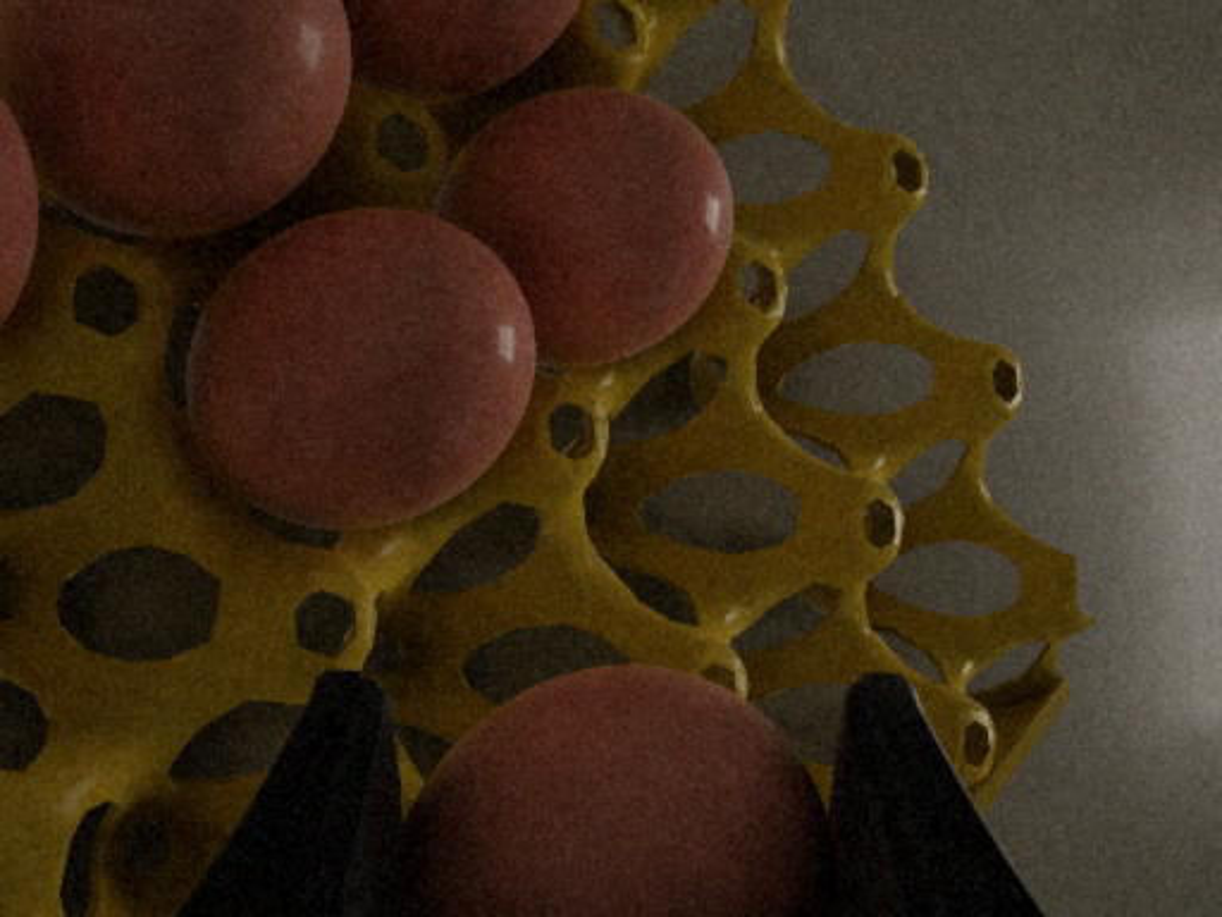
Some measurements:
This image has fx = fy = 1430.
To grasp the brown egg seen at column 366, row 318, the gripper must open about 4.6 cm.
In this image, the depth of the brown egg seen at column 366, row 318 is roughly 17.2 cm.
